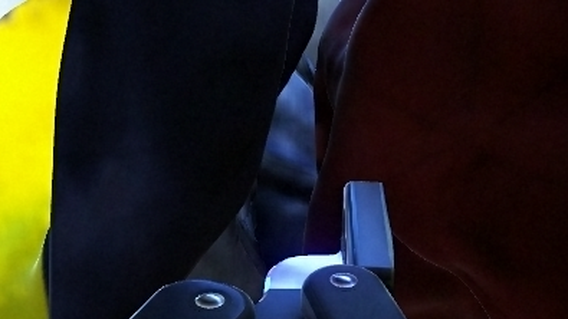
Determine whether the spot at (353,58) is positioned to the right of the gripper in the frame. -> no
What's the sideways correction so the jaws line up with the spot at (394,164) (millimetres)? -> left 18 mm
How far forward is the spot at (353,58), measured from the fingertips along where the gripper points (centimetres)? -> approximately 3.2 cm
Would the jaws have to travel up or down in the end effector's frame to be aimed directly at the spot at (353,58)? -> up
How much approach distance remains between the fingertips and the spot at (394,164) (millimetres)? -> approximately 13 mm
